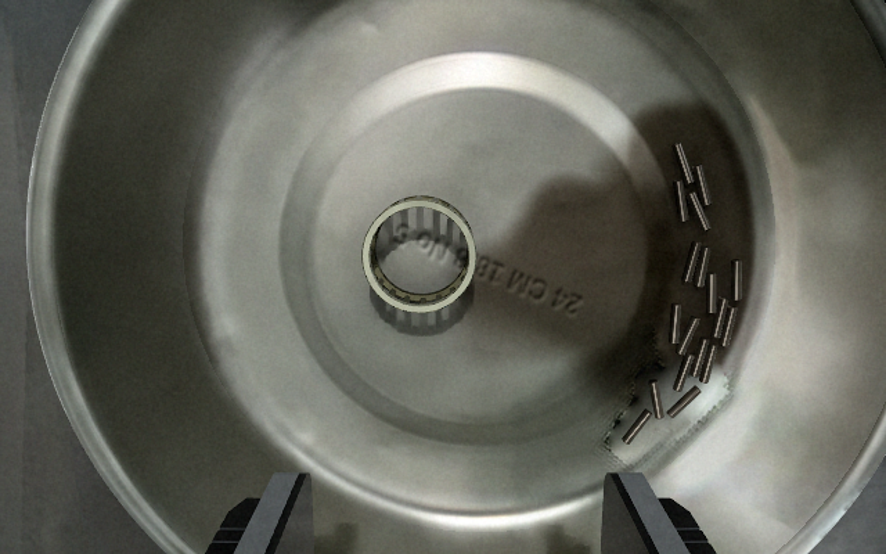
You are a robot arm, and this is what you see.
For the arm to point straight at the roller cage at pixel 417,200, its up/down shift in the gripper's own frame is 5.7 centimeters up.
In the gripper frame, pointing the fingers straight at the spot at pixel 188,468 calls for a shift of 7.8 centimeters left and 2.1 centimeters down.
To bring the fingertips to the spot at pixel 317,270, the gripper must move 4.3 centimeters left, 3.3 centimeters up and 8.8 centimeters forward.
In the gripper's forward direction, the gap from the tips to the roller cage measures 7.1 centimeters.
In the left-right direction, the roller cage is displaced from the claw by 1.0 centimeters left.
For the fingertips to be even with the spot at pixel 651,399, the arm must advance 9.0 centimeters.
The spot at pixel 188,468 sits 10.2 centimeters from the gripper's fingertips.
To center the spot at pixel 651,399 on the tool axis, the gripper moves 6.6 centimeters right and 1.1 centimeters down.
